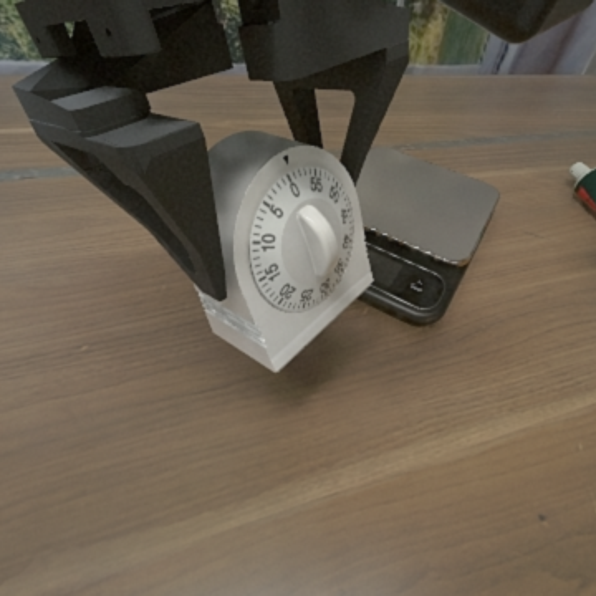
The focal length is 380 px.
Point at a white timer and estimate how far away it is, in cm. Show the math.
Pixel: (282, 222)
Edges: (272, 370), (298, 142)
Size in the image = √((298 - 272)² + (370 - 142)²) = 229 px
Physical size ≈ 9.6 cm
Distance = focal length · physical size / size in the image = 380 · 9.6 / 229 = 15.9 cm
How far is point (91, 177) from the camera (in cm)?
12.7
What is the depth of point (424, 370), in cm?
26.5
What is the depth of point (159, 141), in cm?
8.9
